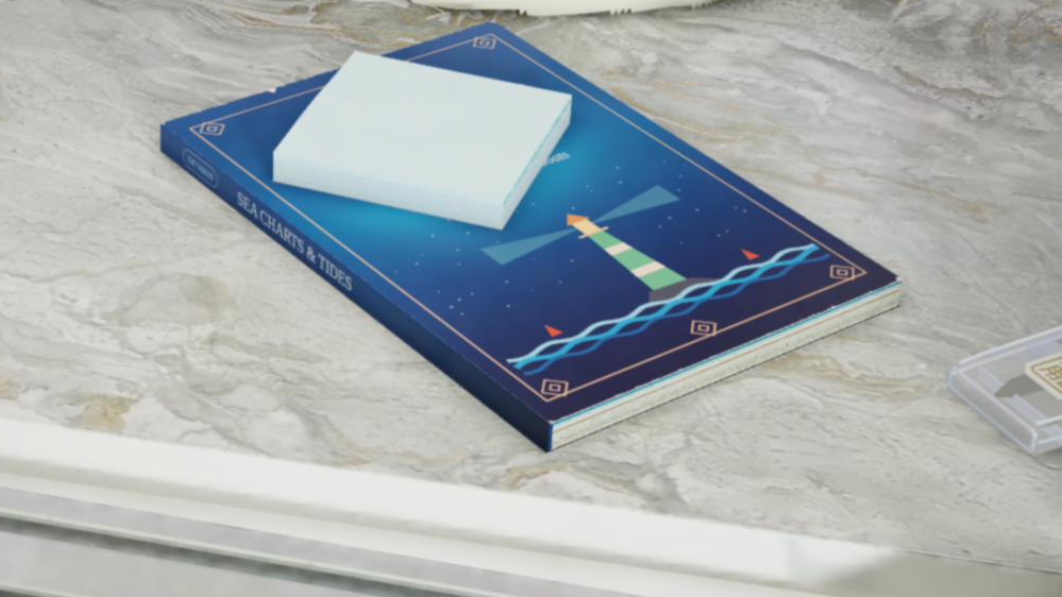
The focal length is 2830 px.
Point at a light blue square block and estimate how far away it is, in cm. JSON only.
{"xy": [380, 126], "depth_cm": 91.1}
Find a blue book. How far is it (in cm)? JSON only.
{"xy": [609, 258], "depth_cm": 86.9}
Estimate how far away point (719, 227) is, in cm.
88.7
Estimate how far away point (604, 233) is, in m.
0.881
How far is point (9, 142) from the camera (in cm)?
93.8
